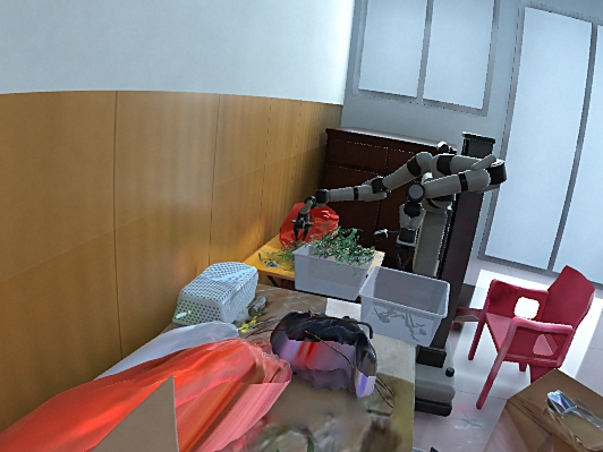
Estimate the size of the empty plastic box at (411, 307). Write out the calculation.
Physical span ≈ 29.0 cm
Edge pixels: (358, 294), (446, 316)
Apparent span = √((446 − 358)² + (316 − 294)²) = 91 px
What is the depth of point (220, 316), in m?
1.342
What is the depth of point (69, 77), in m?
0.788
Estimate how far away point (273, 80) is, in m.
2.019
